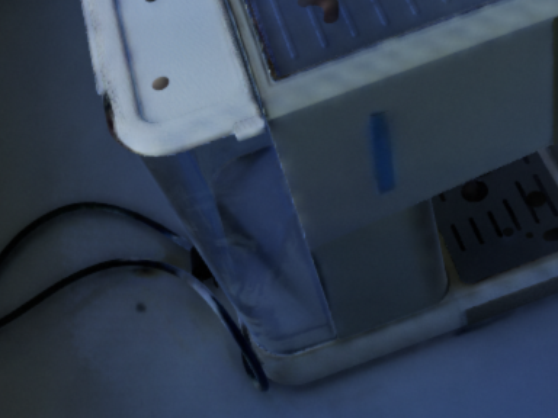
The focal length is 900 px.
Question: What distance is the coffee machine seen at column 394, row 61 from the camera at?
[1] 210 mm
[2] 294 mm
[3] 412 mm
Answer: 3

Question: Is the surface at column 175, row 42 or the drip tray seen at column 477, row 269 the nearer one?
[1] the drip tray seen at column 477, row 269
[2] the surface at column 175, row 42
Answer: 2

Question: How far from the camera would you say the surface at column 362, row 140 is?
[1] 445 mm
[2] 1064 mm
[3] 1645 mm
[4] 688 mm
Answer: 1

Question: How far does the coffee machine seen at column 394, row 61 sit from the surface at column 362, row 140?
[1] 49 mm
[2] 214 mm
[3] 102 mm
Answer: 1

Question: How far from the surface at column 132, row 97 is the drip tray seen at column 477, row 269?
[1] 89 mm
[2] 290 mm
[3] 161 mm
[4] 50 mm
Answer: 2

